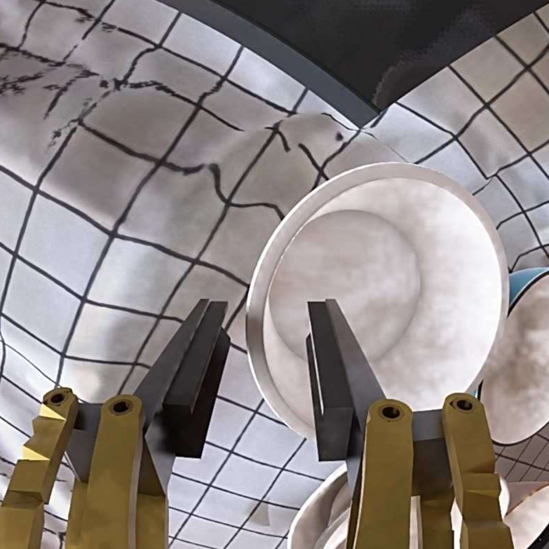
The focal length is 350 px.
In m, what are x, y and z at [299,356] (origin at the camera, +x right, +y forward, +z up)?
(0.016, 0.221, -0.053)

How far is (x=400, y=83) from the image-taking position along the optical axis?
0.092m

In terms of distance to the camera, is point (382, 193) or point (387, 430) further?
point (382, 193)

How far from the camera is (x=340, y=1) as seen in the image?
0.075 m

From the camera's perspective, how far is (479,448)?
0.055m

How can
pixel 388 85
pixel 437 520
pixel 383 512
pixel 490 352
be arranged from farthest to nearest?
1. pixel 490 352
2. pixel 388 85
3. pixel 437 520
4. pixel 383 512

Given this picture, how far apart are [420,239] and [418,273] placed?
0.094 feet

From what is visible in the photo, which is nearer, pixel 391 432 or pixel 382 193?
pixel 391 432

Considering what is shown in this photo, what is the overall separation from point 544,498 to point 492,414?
0.692 ft

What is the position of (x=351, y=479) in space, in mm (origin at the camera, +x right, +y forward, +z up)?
(19, 76, -51)

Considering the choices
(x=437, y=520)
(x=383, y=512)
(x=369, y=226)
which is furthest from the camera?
(x=369, y=226)

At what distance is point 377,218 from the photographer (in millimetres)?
217

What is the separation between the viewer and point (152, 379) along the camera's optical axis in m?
0.089

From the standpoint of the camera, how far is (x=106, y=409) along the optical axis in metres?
0.069

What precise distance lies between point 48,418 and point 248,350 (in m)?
0.090

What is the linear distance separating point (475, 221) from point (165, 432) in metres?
0.166

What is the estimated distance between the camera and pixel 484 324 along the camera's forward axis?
0.576 feet

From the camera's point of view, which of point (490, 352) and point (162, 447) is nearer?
point (162, 447)

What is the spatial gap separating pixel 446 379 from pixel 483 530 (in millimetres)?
163

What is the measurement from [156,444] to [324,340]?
0.061m

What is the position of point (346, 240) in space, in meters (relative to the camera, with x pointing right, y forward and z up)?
(0.045, 0.217, 0.022)

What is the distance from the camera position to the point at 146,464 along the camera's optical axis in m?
0.070

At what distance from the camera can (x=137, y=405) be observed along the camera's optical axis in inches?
2.81
